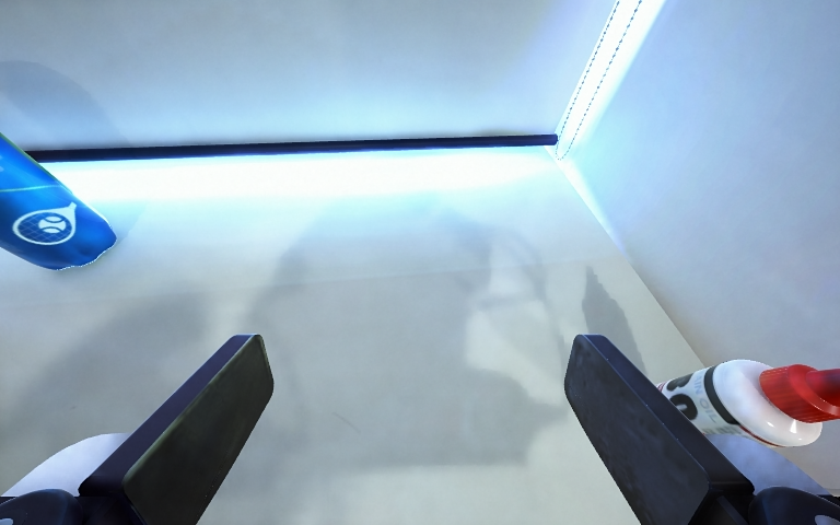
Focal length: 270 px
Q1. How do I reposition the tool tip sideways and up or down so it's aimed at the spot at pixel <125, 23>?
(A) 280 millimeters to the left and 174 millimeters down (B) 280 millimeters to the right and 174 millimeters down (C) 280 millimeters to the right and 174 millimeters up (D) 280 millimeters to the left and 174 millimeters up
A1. D

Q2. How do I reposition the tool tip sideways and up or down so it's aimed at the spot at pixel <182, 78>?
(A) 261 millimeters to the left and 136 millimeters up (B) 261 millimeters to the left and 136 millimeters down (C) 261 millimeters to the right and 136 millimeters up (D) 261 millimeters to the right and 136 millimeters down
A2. A

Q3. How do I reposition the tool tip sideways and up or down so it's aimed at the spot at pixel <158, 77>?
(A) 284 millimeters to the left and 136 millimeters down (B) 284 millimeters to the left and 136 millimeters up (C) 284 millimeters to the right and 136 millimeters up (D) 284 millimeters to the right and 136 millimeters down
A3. B

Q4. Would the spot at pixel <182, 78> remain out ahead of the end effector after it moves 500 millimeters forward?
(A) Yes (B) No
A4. B

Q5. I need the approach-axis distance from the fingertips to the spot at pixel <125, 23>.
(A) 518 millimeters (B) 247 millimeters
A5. B

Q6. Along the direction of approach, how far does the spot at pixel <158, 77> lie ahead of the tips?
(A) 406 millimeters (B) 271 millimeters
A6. B

